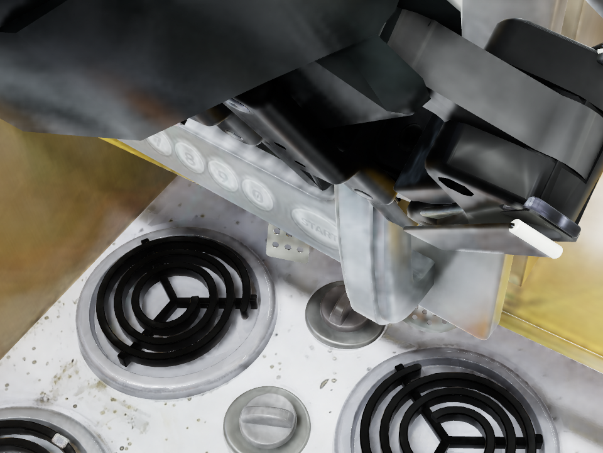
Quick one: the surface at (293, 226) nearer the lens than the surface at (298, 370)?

yes

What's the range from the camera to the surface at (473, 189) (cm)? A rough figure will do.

13

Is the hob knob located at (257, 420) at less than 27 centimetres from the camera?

no

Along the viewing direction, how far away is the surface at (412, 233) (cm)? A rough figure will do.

18

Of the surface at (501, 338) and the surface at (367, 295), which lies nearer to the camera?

surface at (367, 295)

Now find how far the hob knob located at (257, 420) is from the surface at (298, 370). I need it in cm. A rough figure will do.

5

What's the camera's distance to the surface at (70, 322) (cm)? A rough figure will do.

62

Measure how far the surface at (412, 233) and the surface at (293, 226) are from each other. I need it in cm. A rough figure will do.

15

